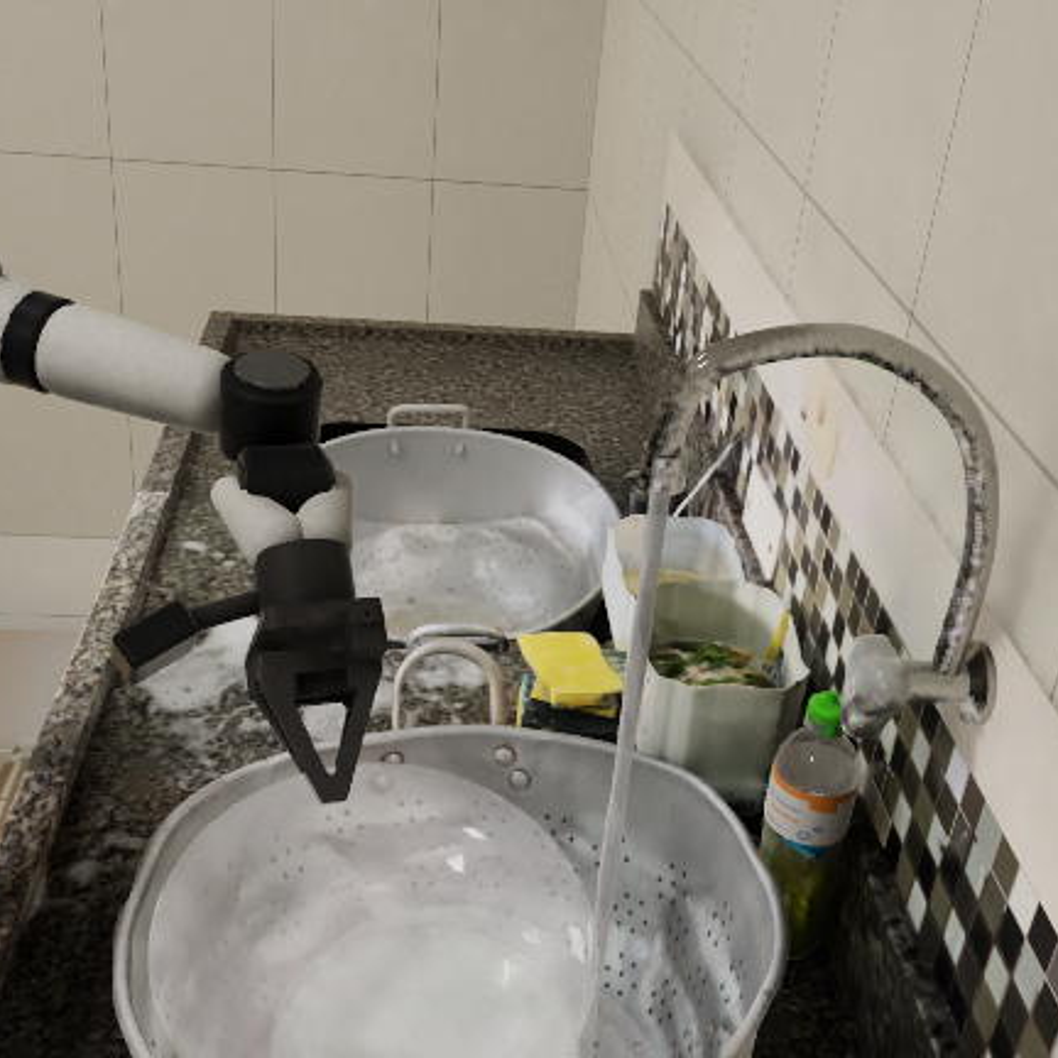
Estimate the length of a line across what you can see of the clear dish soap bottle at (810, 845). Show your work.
Physical span ≈ 5.4 cm
Endpoints: (762, 833), (837, 852)
Span in the image = sqrt((837 - 762)^2 + (852 - 833)^2) = 77 px
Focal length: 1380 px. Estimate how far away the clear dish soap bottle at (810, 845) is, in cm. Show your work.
Distance from the camera = focal length * physical span / span in the image = 1380 * 5.4 / 77 = 96.8 cm
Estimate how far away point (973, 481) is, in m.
0.765
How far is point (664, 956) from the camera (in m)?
1.082
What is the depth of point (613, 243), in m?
2.536
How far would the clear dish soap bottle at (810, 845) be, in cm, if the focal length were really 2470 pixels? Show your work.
Distance from the camera = focal length * physical span / span in the image = 2470 * 5.4 / 77 = 173.2 cm
